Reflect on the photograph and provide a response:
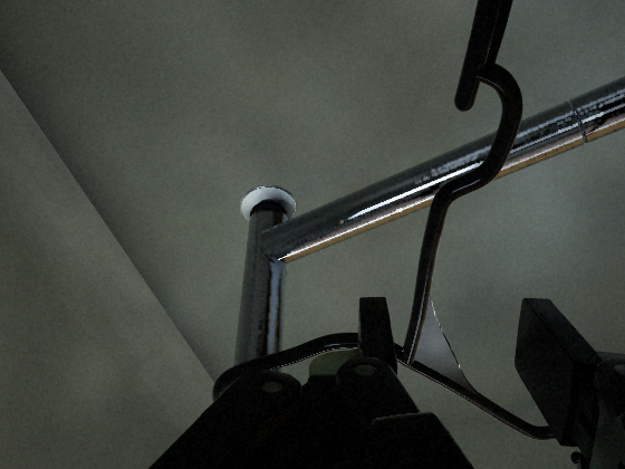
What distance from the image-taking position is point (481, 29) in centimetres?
16.9

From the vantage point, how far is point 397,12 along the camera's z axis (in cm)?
144.9

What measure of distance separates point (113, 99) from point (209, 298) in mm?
639

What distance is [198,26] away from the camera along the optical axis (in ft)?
5.025

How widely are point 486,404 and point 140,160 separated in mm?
1558

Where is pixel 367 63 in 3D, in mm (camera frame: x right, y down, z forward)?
(135, -417, 1508)

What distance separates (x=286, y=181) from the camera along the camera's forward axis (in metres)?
1.678

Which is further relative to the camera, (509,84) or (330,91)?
(330,91)

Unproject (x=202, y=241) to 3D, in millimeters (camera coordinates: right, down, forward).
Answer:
(-322, 22, 1801)

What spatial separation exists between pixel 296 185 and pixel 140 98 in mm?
469

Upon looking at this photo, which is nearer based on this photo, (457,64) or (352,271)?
(457,64)

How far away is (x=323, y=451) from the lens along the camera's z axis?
0.120 metres

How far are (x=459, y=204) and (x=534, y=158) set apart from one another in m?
1.350

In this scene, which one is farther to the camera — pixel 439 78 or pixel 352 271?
pixel 352 271

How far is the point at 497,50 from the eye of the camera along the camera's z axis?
6.88 inches

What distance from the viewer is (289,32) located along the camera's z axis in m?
1.506

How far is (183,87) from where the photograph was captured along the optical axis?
1606 mm
